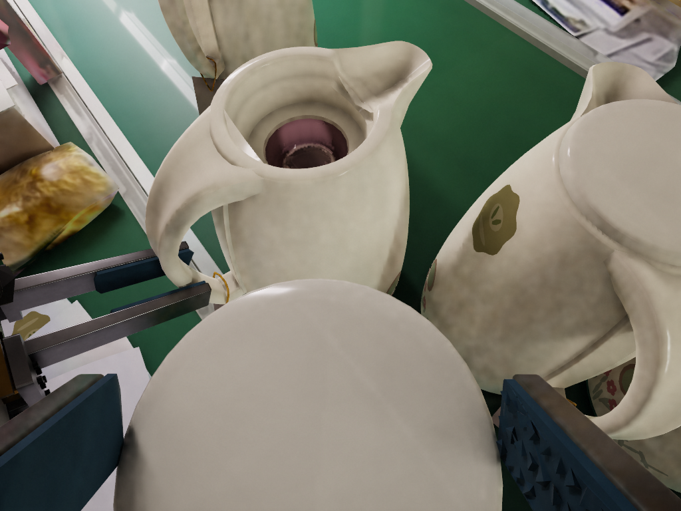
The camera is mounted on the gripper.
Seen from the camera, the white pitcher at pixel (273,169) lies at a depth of 17 cm.
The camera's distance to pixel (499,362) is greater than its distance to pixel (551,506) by 18 cm.
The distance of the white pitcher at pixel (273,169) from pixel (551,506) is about 15 cm.
